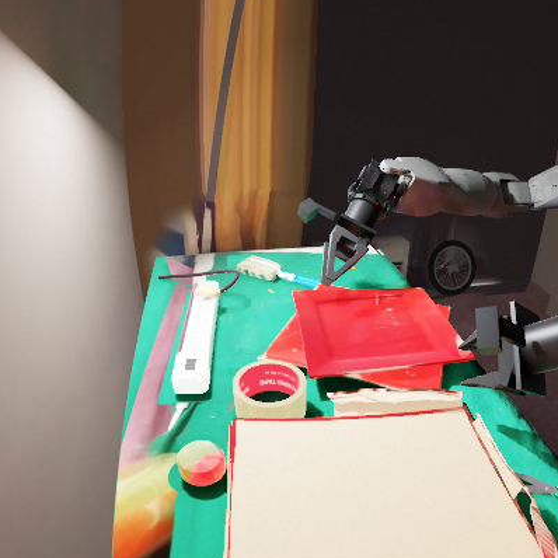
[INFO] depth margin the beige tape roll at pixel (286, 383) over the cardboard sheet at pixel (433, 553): 0.29 meters
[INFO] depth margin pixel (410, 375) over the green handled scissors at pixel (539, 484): 0.19 meters
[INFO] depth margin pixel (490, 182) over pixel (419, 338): 0.21 meters
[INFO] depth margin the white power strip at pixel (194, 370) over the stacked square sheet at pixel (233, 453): 0.19 meters
